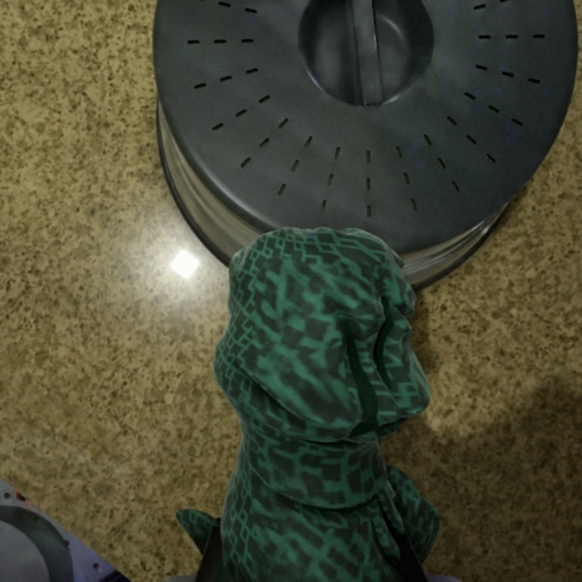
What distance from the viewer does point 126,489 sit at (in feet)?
0.854

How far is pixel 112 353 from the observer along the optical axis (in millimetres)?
261

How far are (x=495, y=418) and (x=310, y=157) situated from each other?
0.223m

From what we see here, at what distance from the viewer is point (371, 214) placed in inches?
6.94

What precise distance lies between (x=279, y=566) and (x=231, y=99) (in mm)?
190

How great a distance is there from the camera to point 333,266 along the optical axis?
10.9 centimetres

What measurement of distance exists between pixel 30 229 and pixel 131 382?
5.20 inches

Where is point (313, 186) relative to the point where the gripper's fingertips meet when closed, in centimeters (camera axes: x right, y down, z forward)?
(0.5, -15.0, 2.8)

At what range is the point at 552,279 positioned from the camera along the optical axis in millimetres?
259

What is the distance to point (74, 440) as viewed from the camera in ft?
0.856

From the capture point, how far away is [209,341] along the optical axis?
26.1 centimetres

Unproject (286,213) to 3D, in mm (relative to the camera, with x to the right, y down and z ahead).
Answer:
(-2, -38, 176)

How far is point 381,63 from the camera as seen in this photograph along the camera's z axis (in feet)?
0.634

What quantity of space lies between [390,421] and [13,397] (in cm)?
28.3

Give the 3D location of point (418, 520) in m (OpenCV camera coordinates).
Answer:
(0.050, 0.089, 0.141)

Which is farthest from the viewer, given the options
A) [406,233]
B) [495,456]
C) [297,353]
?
[495,456]

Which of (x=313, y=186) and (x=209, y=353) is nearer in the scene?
(x=313, y=186)

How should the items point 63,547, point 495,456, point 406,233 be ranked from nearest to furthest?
1. point 406,233
2. point 495,456
3. point 63,547

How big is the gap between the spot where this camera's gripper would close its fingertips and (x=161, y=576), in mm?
183

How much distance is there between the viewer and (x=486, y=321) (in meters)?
0.259

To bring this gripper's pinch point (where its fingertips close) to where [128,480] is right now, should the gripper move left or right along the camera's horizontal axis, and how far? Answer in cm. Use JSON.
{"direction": "left", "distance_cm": 12.3}

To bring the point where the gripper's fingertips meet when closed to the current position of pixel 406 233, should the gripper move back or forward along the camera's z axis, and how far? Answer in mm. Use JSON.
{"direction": "forward", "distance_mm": 27}

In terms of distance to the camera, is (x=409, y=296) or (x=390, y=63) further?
(x=390, y=63)

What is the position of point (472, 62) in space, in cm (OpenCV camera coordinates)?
(8.9, -11.2, 17.7)

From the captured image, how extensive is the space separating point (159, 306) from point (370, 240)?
7.41 inches

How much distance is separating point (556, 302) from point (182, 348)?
0.883 feet

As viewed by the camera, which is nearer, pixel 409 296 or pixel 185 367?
pixel 409 296
